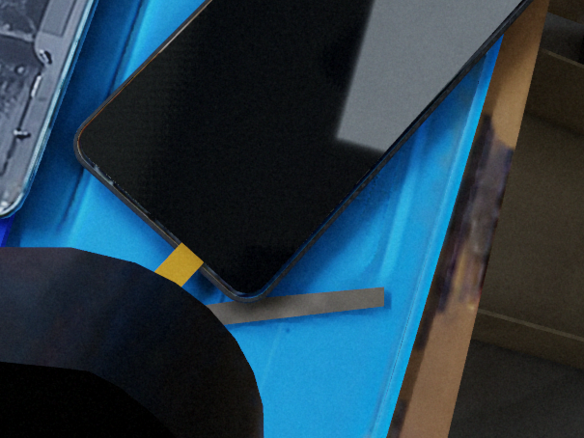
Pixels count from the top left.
Say which is nearer to the lens: pixel (242, 427) or the black screen panel at pixel (348, 82).
It's pixel (242, 427).
Tell me how far into the scene pixel (382, 210) sits, measured from the camera. (Unit: metres)
It's roughly 0.249 m from the lens.
How far into the scene is pixel (369, 297), counting from the camera, in metres?
Roughly 0.241 m.
In three-dimensional space, how far apart are the black screen panel at pixel (348, 82) and pixel (504, 295), in metres?
0.659 m
